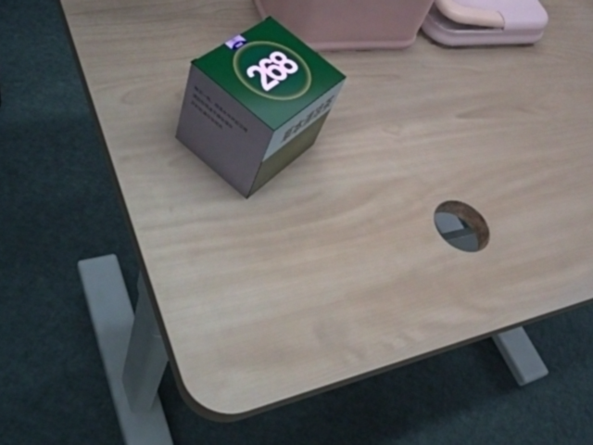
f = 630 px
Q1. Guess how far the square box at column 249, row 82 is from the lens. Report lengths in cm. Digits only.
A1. 41.2

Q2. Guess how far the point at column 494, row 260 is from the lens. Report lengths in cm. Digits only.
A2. 49.3

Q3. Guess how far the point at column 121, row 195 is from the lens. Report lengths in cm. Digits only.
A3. 43.0

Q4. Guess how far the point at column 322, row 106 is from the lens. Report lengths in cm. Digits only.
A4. 44.5

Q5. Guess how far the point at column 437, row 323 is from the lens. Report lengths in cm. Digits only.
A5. 44.5

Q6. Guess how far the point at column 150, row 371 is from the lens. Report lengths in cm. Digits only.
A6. 74.0

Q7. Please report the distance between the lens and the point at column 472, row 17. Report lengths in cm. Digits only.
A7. 61.1

